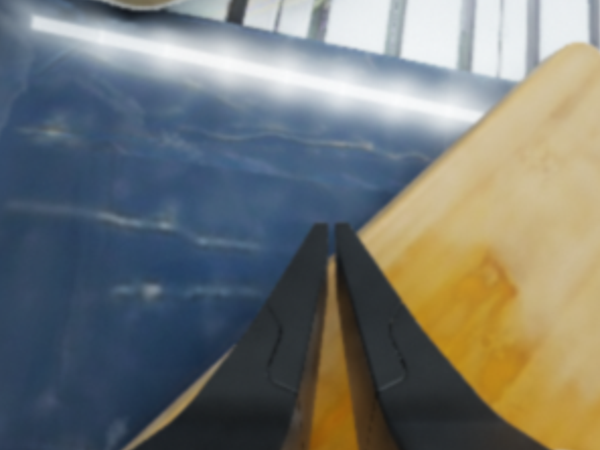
**Question:** Pixel (534, 274) is how far from the camera?
**Answer:** 4.8 in

**Question:** I'd like the distance from the camera to pixel (88, 153).
**Answer:** 5.1 in

**Question:** Please tell me the depth of pixel (155, 207) as seen from the camera.
**Answer:** 5.2 in

**Question:** Depth to pixel (132, 80), please.
**Answer:** 5.1 in

**Question:** How far into the scene is pixel (323, 406), counting from the camera?
**Answer:** 4.7 in

**Question:** Find the distance between pixel (574, 116) and the camera.
**Answer:** 4.7 in

**Question:** Quick one: depth of pixel (47, 398)?
**Answer:** 5.2 in

**Question:** Distance of pixel (323, 406) relative to pixel (574, 116)?
**Answer:** 6.3 in

